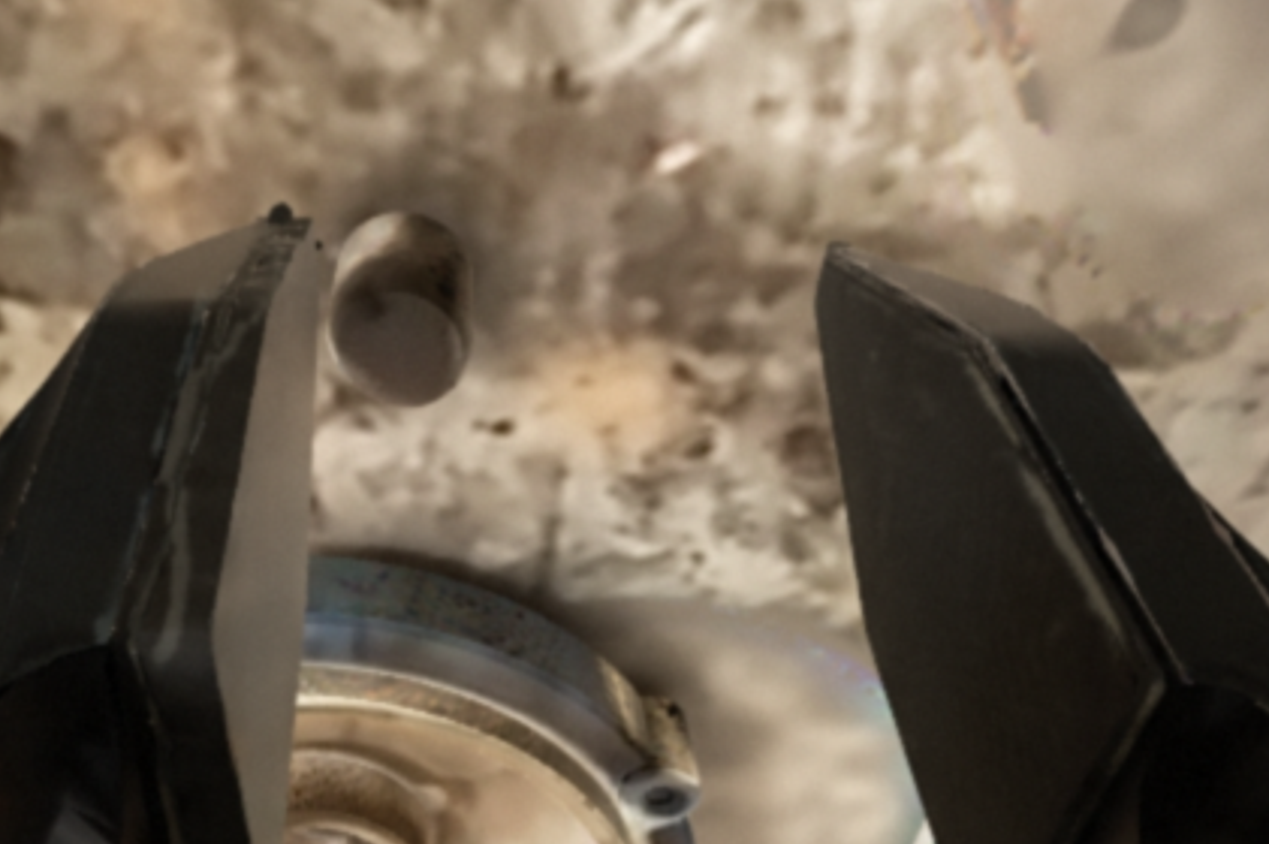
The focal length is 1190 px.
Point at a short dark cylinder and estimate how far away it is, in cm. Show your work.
Position in the image: (417, 348)
Edges: (399, 211), (399, 406)
Span in pixels = 406 − 211 = 195 px
Physical span ≈ 2.3 cm
Distance = focal length × physical span ÷ span in pixels = 1190 × 2.3 ÷ 195 = 14.0 cm
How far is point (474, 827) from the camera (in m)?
0.19
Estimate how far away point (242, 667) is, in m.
0.06
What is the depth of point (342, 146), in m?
0.14
